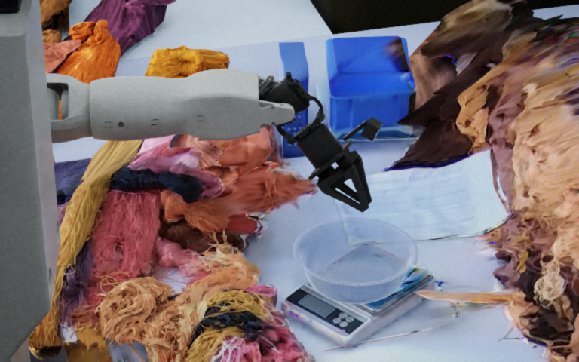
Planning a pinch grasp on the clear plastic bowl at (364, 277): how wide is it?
0.6 feet.
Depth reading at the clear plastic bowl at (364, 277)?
9.1 feet.
